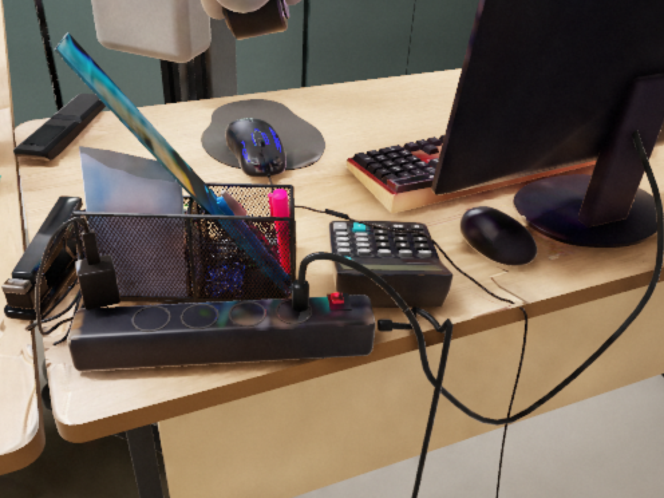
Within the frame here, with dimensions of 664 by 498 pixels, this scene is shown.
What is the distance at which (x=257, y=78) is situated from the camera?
254.1 centimetres

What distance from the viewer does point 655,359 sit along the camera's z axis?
1.09m

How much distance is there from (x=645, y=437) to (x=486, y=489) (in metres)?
0.42

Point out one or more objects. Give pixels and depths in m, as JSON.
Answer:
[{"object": "teal ruler", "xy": [109, 98], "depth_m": 0.570}, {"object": "black gaming mouse", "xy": [263, 151], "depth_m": 0.883}, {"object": "black power strip", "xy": [165, 339], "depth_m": 0.578}, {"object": "black cord", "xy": [44, 257], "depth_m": 0.557}, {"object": "black mesh desk organizer", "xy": [260, 288], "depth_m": 0.697}]

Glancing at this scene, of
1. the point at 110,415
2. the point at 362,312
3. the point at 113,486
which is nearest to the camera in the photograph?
the point at 110,415

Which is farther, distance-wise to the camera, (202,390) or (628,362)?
(628,362)

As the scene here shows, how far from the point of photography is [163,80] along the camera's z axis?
1174mm

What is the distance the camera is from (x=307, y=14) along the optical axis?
2.50 meters

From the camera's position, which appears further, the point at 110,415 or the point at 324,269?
the point at 324,269

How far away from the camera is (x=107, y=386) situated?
1.908 ft

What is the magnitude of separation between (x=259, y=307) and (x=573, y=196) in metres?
0.47

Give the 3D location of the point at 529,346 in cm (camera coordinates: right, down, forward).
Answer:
(27.4, 13.5, 91.6)

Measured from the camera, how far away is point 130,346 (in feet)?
1.89

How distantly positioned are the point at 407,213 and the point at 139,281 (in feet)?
1.13

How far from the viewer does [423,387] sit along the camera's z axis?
0.87 meters

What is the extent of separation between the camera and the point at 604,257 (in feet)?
2.56

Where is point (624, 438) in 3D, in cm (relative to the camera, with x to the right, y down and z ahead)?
(66.4, 43.0, 149.8)

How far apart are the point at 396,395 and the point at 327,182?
29.6cm
